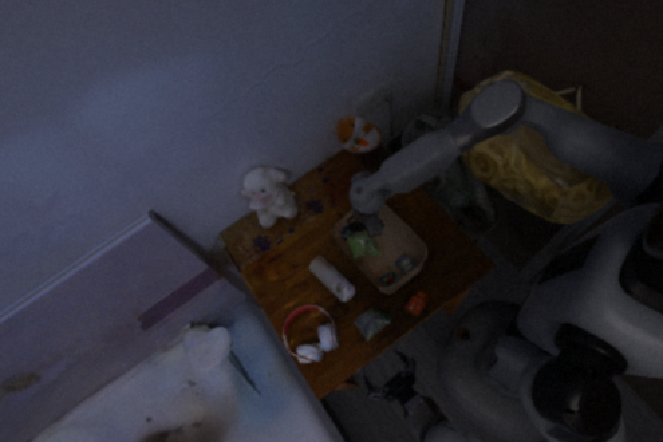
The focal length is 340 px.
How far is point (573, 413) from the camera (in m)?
0.481
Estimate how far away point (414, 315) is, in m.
1.116
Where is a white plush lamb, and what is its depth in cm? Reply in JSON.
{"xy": [272, 190], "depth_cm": 121.2}
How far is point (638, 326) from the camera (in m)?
0.485
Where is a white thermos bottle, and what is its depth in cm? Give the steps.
Pixel: (334, 281)
Endpoints: (313, 259), (350, 297)
Size in the image = √((350 - 313)² + (297 - 259)²) = 53 px
Real size ≈ 18.6 cm
Depth = focal length · real size / size in the image = 340 · 18.6 / 53 = 119.3 cm
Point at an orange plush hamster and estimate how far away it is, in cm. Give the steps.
Pixel: (356, 139)
Endpoints: (336, 134), (381, 134)
Size in the image = 381 - 336 = 45 px
Real size ≈ 17.1 cm
Depth = focal length · real size / size in the image = 340 · 17.1 / 45 = 129.2 cm
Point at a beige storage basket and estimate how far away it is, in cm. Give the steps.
Pixel: (398, 236)
Endpoints: (357, 267), (402, 221)
Size in the image = √((402 - 357)² + (267 - 221)²) = 64 px
Real size ≈ 22.4 cm
Depth = focal length · real size / size in the image = 340 · 22.4 / 64 = 119.0 cm
